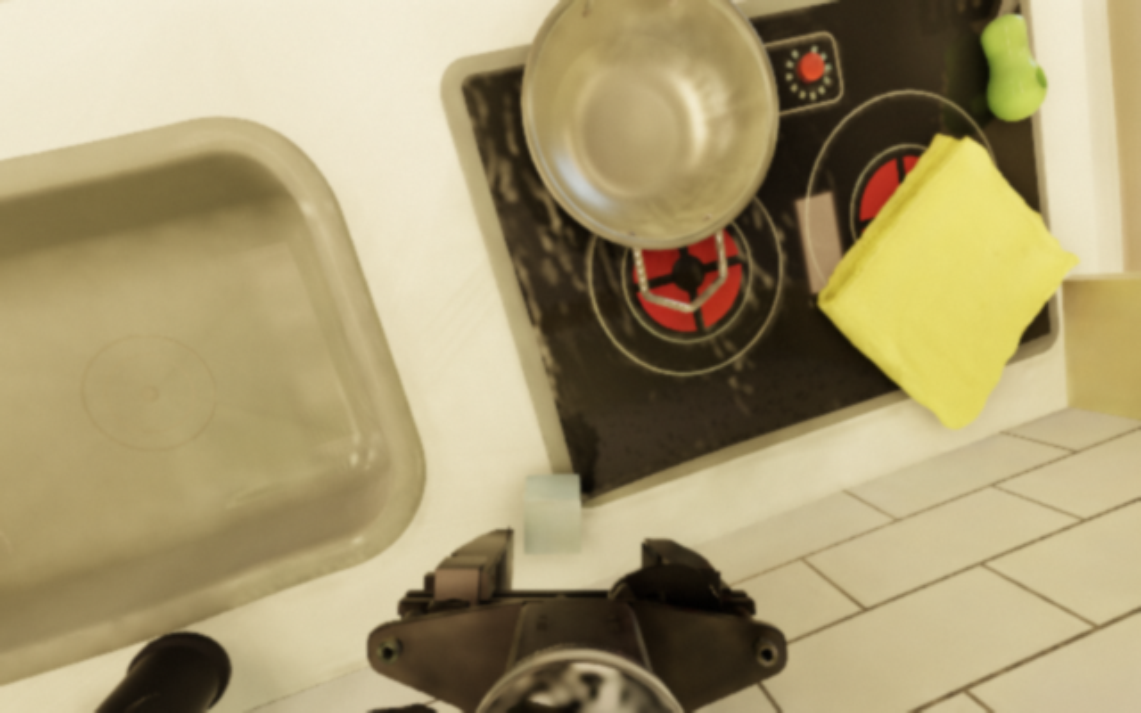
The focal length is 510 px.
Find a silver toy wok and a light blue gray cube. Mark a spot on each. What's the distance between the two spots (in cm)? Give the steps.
Silver toy wok: at (635, 77), depth ~ 20.9 cm
Light blue gray cube: at (551, 514), depth ~ 20.2 cm
Offset across the image ~ 18.1 cm
Depth offset = 20.9 - 20.2 = 0.7 cm
Straight-line distance = sqrt(offset across the image**2 + depth offset**2) = sqrt(18.1**2 + 0.7**2) = 18.1 cm
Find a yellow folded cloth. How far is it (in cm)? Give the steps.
Pixel: (977, 239)
Opposite edges: (884, 371), (1018, 194)
Size in pixels = sqrt((1018 - 884)**2 + (371 - 194)**2) = 222 px
True size ~ 10.7 cm
Depth = focal length * true size / size in pixels = 510 * 10.7 / 222 = 24.6 cm
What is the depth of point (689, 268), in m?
0.23
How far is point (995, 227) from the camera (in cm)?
24.3
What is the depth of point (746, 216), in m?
0.23
